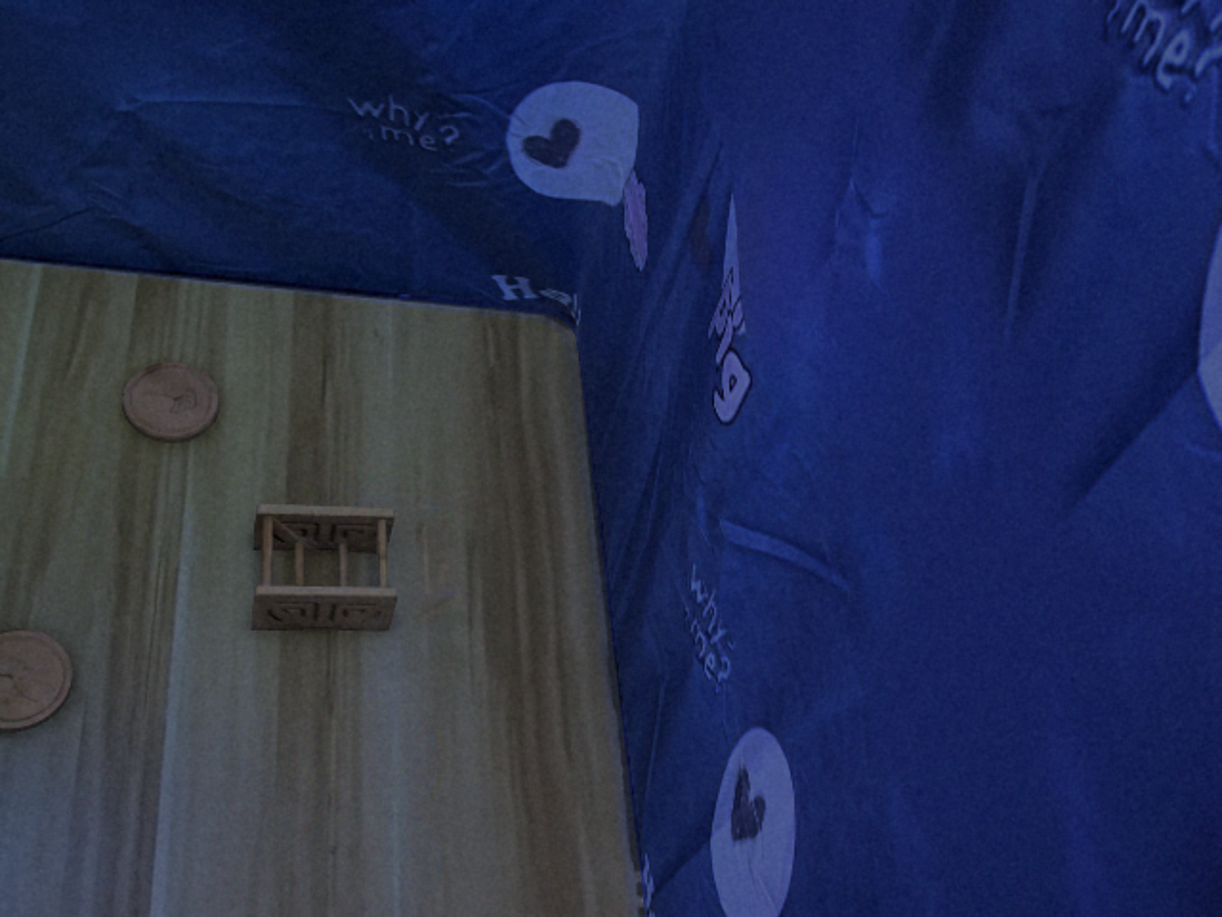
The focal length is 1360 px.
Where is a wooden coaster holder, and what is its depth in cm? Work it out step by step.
Pixel: (272, 600)
Endpoints: (262, 567), (387, 567)
Size in pixels = 387 - 262 = 125 px
Real size ≈ 9.6 cm
Depth = focal length * real size / size in pixels = 1360 * 9.6 / 125 = 104.4 cm
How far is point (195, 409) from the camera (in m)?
1.154
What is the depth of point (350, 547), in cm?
112.1
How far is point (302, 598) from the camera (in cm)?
103.5
